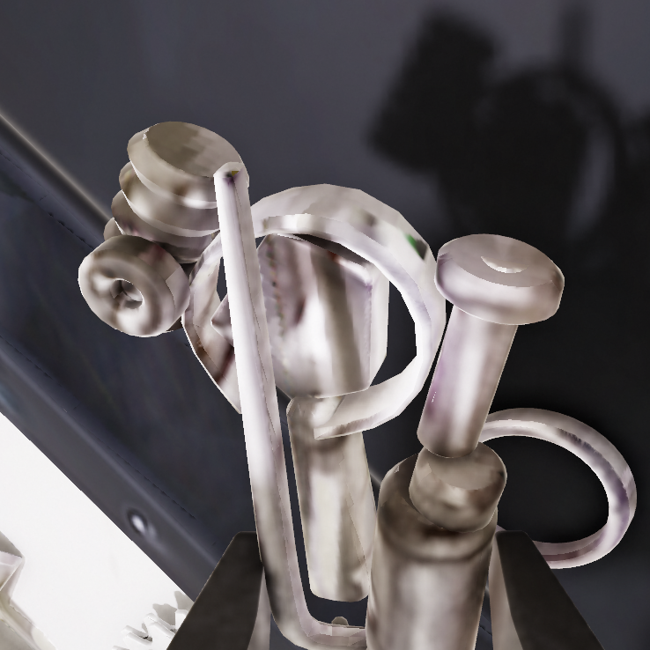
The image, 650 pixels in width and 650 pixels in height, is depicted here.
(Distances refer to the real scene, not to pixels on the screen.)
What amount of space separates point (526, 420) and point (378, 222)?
77 millimetres

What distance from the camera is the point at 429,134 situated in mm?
154

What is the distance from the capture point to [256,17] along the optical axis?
15.8cm

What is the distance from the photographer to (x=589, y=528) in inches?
6.99

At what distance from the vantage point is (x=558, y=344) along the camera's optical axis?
161 mm

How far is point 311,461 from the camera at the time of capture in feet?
0.396

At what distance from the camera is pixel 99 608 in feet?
0.967

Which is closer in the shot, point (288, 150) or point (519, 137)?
point (519, 137)

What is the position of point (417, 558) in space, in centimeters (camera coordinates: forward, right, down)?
(11.6, 1.2, 2.9)

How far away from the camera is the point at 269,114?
167 mm

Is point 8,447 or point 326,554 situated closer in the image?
point 326,554

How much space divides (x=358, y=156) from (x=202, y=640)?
0.292 feet

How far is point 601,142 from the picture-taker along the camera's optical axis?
0.141 metres

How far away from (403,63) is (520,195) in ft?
0.093

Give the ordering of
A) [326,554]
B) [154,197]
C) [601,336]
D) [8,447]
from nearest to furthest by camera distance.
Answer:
[154,197] → [326,554] → [601,336] → [8,447]

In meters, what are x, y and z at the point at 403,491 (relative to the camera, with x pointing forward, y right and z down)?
(0.118, 0.010, 0.021)

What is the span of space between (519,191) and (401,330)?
38 millimetres

